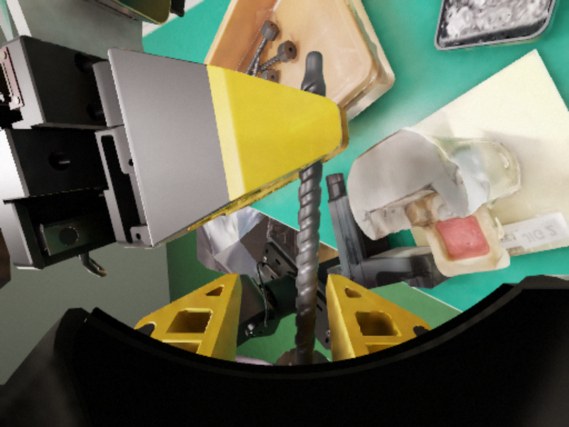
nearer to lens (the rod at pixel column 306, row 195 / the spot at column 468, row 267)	The rod at pixel column 306, row 195.
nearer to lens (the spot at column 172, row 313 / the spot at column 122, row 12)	The spot at column 172, row 313.
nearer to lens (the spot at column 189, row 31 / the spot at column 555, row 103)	The spot at column 555, row 103.
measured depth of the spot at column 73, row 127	3.7 in.
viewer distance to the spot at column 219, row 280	4.1 in.
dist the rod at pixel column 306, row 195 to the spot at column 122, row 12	4.1 in.
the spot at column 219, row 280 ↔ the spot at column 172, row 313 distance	0.8 in.
